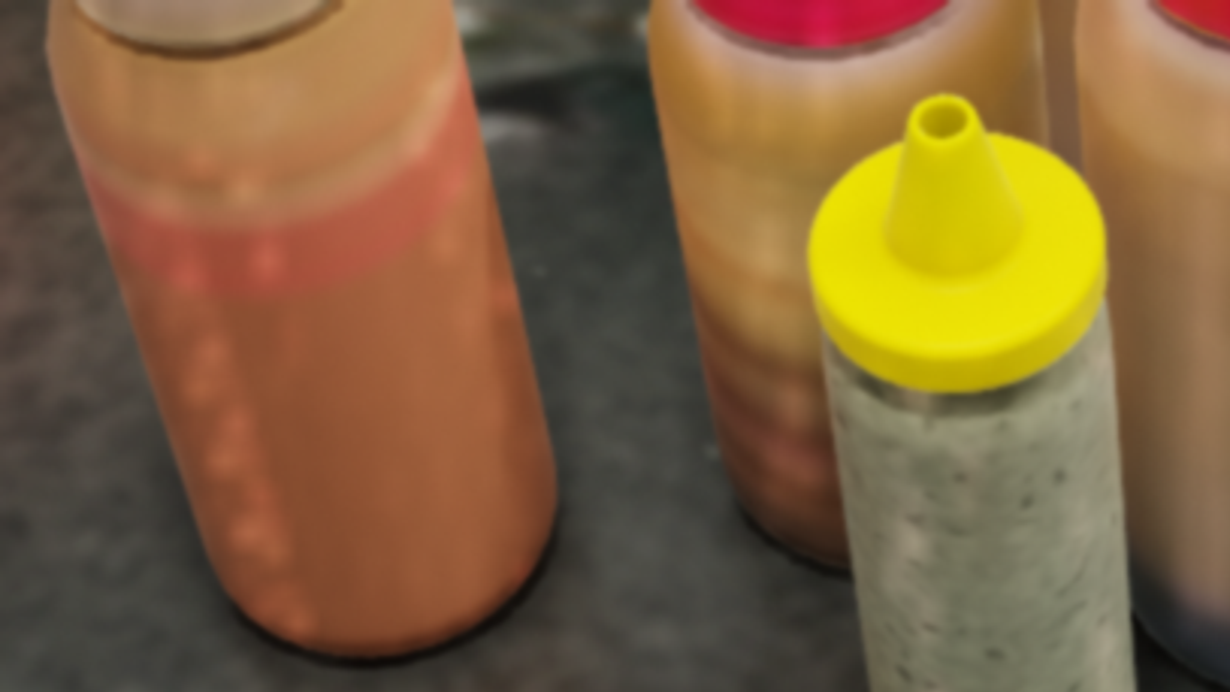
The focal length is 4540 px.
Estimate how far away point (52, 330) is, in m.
0.913
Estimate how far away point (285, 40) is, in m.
0.732
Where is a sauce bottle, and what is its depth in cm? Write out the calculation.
Pixel: (382, 361)
Endpoints: (139, 346), (510, 263)
Span in pixels = sqrt((510 - 139)^2 + (346 - 263)^2) = 380 px
Actual span ≈ 6.7 cm
Distance = focal length * actual span / span in pixels = 4540 * 6.7 / 380 = 80.0 cm
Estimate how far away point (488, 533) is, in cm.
83.5
